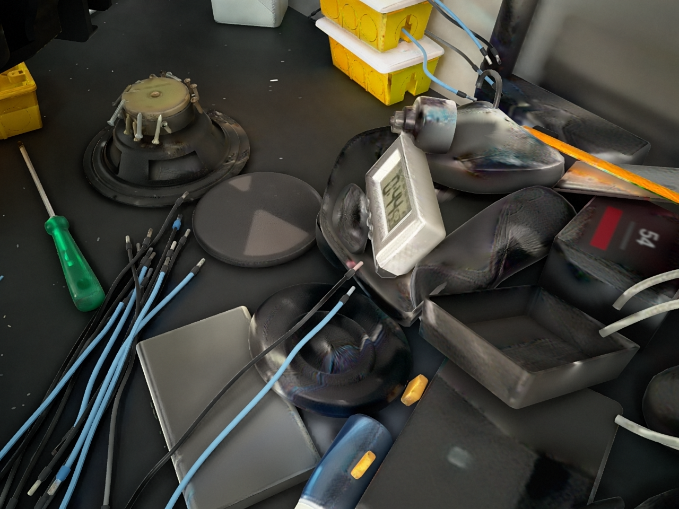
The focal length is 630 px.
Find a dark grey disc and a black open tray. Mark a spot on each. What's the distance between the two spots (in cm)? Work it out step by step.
Dark grey disc: pixel (252, 229), depth ≈ 48.9 cm
Black open tray: pixel (542, 354), depth ≈ 38.9 cm
Difference across the image ≈ 20.8 cm
Depth difference = 48.9 - 38.9 = 10.0 cm
Distance = √(difference across the image² + depth difference²) = √(20.8² + 10.0²) = 23.1 cm
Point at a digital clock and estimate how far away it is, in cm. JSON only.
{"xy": [407, 211], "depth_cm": 42.4}
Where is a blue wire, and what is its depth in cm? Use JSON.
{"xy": [74, 368], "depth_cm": 39.8}
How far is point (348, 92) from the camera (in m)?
0.64
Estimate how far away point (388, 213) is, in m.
0.45
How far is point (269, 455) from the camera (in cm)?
35.7
